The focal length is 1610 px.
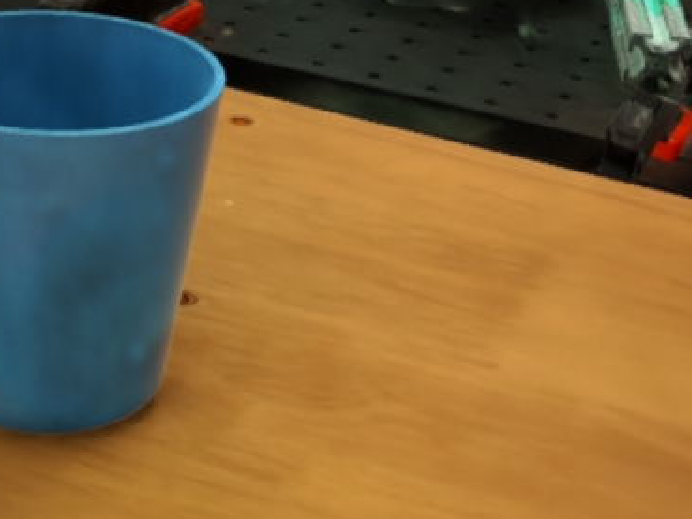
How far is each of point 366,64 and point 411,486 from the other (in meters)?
0.336

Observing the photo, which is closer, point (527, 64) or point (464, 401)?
point (464, 401)

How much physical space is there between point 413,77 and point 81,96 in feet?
0.951

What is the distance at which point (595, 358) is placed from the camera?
437 mm

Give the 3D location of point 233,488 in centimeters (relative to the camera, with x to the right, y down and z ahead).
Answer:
(-2.6, 5.2, 36.8)

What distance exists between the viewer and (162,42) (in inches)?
15.41

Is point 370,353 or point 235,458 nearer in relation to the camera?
point 235,458

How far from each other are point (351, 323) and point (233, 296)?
0.113 feet

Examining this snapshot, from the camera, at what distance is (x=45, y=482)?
363mm

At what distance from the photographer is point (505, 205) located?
1.707ft

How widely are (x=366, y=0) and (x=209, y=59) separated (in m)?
0.392

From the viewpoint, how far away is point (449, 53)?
706 millimetres

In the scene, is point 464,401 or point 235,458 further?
point 464,401

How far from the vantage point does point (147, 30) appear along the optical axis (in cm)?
39.3

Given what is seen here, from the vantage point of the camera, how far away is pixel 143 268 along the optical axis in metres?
0.360

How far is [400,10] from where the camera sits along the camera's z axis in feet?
2.469

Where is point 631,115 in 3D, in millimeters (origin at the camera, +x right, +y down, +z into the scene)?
(100, -51, 568)
